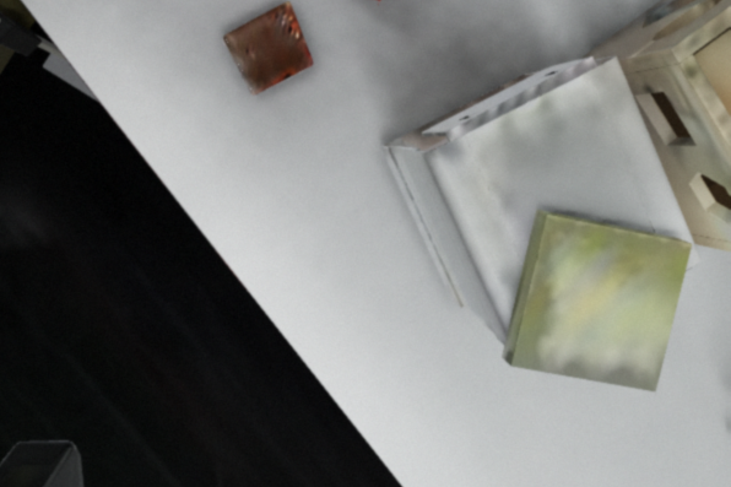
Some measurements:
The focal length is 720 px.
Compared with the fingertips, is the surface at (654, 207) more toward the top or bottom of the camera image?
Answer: Top.
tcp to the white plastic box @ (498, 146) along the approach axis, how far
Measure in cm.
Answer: 27.1
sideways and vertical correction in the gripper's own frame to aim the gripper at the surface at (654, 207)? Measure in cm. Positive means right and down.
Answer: (15.5, 3.4)
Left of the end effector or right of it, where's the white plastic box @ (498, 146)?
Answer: right
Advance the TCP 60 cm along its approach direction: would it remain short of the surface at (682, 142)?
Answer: No.
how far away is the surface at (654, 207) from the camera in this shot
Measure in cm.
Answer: 38.0
